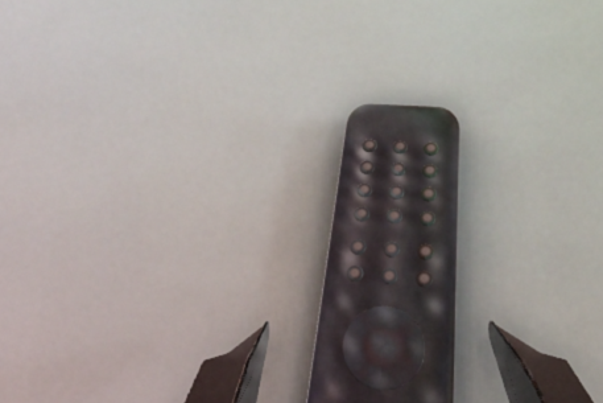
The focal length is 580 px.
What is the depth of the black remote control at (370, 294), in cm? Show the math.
True size ≈ 4.6 cm
Edges: (322, 293), (456, 297)
Apparent size = √((456 - 322)² + (297 - 293)²) = 134 px
Depth = focal length × true size / apparent size = 580 × 4.6 / 134 = 19.9 cm
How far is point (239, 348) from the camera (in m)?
0.157
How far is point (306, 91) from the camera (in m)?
0.269
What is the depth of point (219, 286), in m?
0.223
